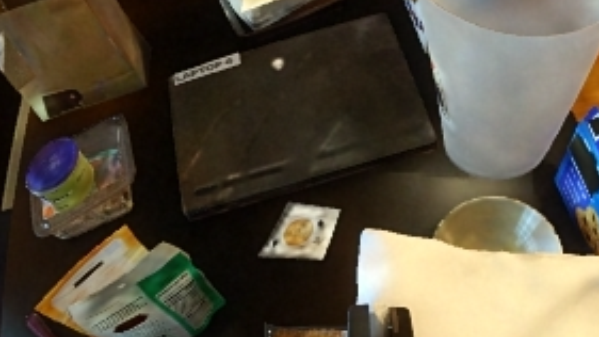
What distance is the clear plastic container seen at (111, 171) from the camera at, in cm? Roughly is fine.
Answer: 77 centimetres.
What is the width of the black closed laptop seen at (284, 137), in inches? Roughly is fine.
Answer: 15 inches.
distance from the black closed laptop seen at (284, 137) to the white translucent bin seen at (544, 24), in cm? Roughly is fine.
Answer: 41 centimetres.
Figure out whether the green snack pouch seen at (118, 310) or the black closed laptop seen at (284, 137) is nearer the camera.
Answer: The green snack pouch.
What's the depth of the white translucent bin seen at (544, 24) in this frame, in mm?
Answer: 706 millimetres.
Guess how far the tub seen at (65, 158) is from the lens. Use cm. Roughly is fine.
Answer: 71 centimetres.
